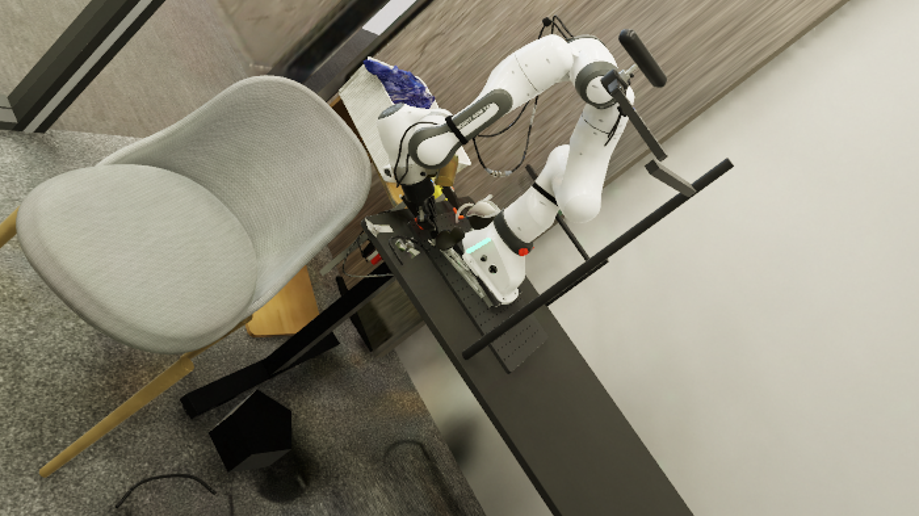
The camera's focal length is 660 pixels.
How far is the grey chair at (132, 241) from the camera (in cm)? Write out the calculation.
True size ~ 46.1 cm
Edges: (65, 173), (225, 336)
Apparent size = sqrt((225 - 65)**2 + (336 - 173)**2) = 228 px
Depth = focal length * true size / apparent size = 660 * 46.1 / 228 = 133.4 cm
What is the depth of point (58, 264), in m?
1.226
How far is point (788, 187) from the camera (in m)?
2.123
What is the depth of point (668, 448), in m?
2.210
